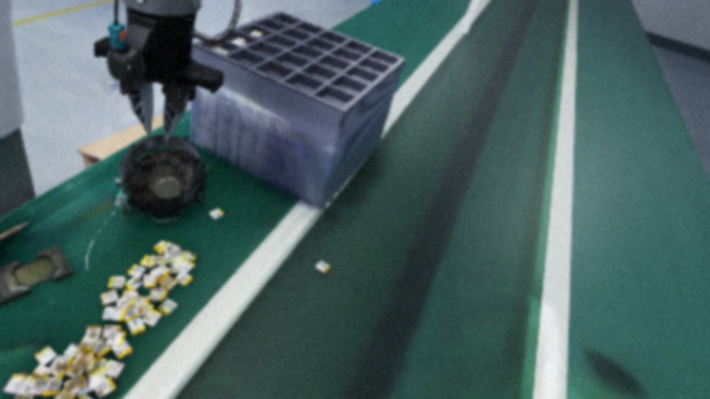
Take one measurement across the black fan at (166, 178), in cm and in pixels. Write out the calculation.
Physical span: about 13.4 cm
Edges: (114, 178), (205, 178)
Span in pixels = 205 - 114 = 91 px
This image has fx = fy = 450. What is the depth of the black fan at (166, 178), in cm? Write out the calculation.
Distance from the camera = focal length * physical span / span in pixels = 450 * 13.4 / 91 = 66.3 cm
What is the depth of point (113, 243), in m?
0.658
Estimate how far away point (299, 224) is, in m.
0.757
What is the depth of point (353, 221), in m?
0.805
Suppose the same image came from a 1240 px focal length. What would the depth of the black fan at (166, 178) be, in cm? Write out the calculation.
Distance from the camera = focal length * physical span / span in pixels = 1240 * 13.4 / 91 = 182.6 cm
